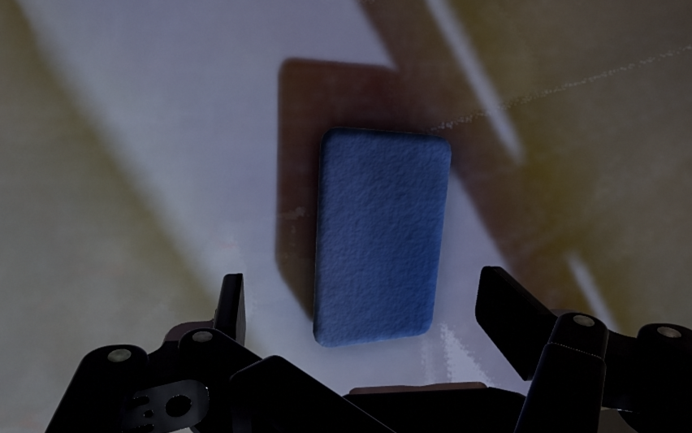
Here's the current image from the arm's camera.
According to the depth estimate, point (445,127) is 233 mm from the camera.
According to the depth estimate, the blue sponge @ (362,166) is 213 mm from the camera.
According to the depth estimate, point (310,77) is 227 mm from the camera.
